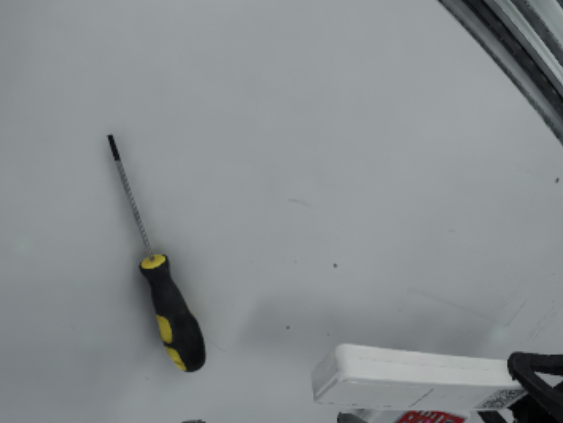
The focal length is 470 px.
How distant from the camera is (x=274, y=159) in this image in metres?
0.267

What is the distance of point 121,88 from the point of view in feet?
0.738

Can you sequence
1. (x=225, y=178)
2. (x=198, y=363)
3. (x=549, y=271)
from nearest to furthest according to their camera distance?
(x=225, y=178), (x=198, y=363), (x=549, y=271)

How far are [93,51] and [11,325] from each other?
0.178 metres

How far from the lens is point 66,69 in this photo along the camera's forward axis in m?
0.212

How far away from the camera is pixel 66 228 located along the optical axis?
0.247 meters

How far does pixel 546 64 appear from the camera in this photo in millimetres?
279

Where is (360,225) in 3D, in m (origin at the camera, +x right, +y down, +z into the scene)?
(0.051, 0.009, 0.305)

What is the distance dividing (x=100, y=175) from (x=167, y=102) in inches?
2.10

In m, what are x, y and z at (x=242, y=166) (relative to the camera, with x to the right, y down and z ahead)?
(-0.022, -0.025, 0.263)

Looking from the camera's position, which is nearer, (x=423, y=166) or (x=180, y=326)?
(x=180, y=326)

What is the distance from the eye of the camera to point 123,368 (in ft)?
0.989

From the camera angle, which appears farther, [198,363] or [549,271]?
[549,271]

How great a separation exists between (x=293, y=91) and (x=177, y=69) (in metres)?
0.064

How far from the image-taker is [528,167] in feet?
1.083

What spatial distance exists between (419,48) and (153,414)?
0.314m

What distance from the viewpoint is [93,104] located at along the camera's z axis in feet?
0.734

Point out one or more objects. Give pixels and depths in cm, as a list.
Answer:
- white remote control (477,382): 24.1 cm
